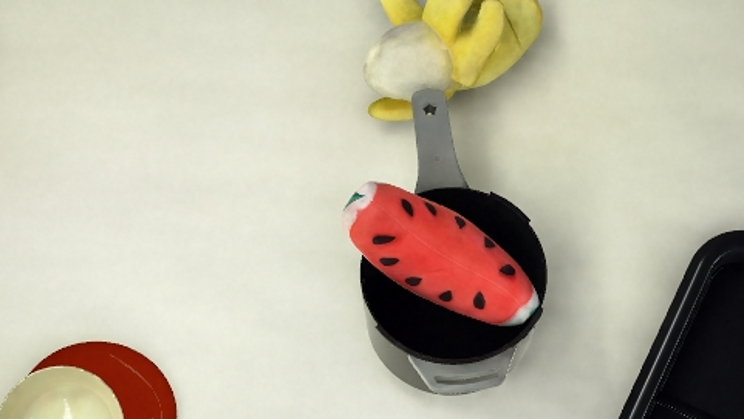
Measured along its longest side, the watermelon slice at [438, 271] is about 13 centimetres.
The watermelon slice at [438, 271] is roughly 5 centimetres across.
